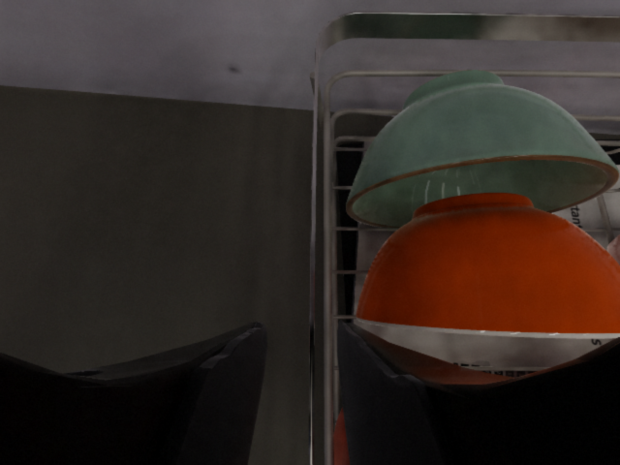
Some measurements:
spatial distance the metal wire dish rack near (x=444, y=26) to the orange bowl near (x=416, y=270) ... 13 cm
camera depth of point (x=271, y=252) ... 24 cm
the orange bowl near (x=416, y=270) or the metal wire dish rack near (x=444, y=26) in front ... The orange bowl
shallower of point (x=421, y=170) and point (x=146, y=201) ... Point (x=421, y=170)
